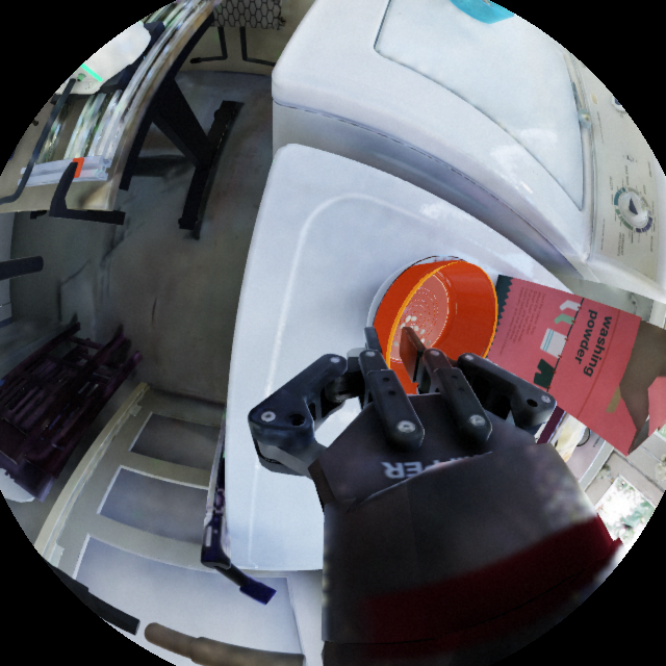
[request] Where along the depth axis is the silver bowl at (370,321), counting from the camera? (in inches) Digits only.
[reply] 7.0
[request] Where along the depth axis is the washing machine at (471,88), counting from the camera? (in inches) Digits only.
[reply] 6.7
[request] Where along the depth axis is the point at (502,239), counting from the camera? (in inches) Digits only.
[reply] 9.3
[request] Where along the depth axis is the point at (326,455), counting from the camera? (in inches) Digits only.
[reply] 2.8
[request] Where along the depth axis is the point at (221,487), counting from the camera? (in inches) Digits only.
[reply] 15.9
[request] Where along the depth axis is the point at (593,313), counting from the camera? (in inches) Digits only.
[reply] 5.3
